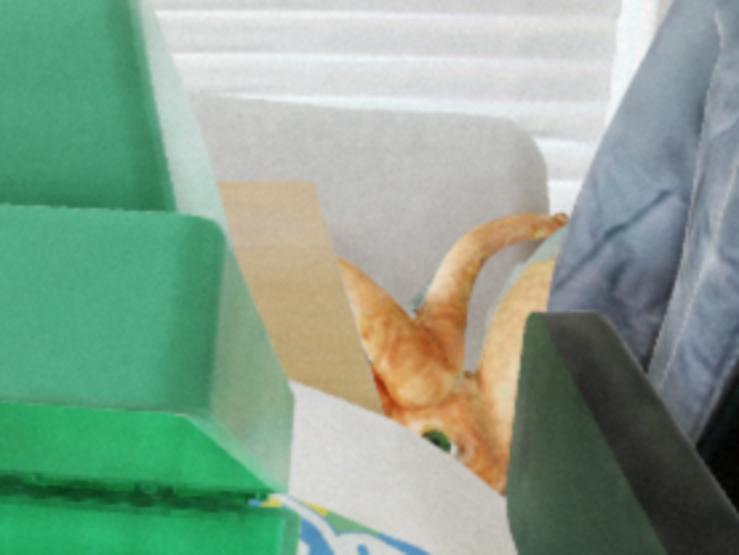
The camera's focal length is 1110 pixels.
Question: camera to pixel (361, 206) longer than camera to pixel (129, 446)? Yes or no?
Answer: Yes.

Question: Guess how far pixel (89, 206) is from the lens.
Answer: Somewhere near 7.2 centimetres.

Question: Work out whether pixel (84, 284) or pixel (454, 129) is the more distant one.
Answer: Farther: pixel (454, 129)

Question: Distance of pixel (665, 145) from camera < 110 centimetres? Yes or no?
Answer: Yes.

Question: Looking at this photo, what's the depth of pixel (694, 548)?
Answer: Roughly 6.4 centimetres.

